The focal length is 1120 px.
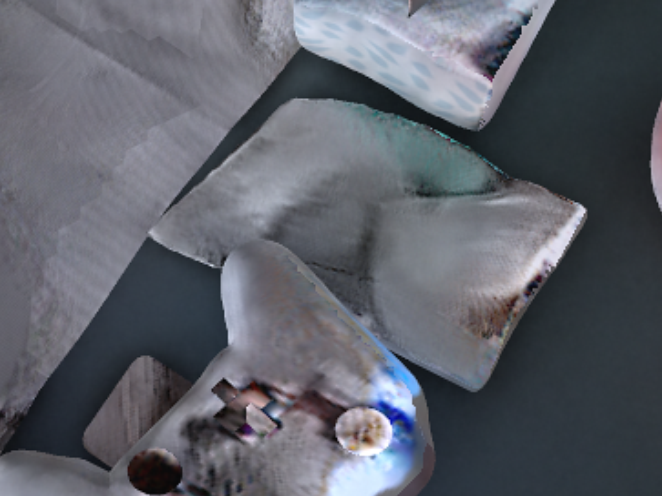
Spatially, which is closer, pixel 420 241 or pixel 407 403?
pixel 407 403

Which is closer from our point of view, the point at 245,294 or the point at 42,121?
the point at 245,294

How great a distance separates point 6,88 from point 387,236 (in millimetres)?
179

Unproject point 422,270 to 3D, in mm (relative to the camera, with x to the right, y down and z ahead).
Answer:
(38, 9, 459)

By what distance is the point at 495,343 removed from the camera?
1.465 feet

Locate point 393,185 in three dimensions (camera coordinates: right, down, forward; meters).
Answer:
(0.026, -0.027, 0.473)

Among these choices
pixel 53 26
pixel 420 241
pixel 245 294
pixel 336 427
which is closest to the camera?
pixel 336 427

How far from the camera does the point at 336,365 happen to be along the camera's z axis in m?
0.422

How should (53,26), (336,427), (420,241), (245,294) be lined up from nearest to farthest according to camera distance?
(336,427) < (245,294) < (420,241) < (53,26)

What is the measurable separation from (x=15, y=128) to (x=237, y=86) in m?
0.097

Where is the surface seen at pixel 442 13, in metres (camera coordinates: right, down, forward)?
(0.044, -0.093, 0.440)

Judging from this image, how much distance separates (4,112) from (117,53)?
56mm

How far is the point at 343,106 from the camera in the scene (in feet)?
1.577

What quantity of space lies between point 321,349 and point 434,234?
2.92 inches

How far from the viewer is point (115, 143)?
489mm

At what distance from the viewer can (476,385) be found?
443 mm

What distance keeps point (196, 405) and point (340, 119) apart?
14.0 centimetres

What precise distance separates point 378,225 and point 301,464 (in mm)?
113

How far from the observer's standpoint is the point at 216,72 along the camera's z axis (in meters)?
0.496

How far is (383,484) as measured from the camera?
406 mm

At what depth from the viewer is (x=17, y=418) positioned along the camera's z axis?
463 millimetres

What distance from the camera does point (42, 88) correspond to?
19.39 inches

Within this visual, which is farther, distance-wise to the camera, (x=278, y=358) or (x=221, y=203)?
(x=221, y=203)
